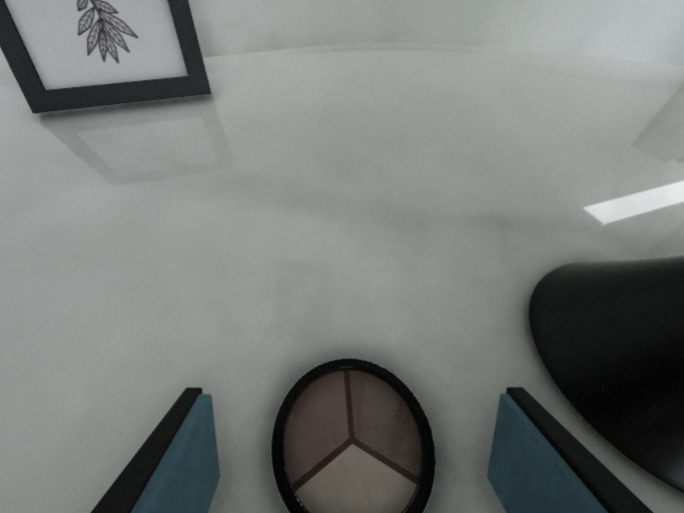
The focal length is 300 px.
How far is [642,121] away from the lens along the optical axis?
0.916 ft

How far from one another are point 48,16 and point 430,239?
35.3 cm

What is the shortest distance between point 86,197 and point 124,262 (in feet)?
0.239

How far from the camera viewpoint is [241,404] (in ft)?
0.377

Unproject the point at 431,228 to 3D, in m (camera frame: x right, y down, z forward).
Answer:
(0.051, -0.017, 0.181)

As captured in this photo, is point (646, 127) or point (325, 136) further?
point (646, 127)

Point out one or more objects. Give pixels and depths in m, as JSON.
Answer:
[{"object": "round makeup pot", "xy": [377, 475], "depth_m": 0.089}]

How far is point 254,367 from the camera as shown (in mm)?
124

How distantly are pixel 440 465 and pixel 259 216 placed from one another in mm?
149

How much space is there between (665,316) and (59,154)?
36.0 cm

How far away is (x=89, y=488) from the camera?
96mm

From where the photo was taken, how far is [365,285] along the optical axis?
0.153 metres

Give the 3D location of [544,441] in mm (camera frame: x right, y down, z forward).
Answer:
(43, 40, 69)

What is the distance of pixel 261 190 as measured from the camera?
0.647 ft

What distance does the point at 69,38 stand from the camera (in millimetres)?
235

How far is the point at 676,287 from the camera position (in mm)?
110

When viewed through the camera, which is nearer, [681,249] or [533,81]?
[681,249]

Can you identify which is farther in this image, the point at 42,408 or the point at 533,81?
the point at 533,81
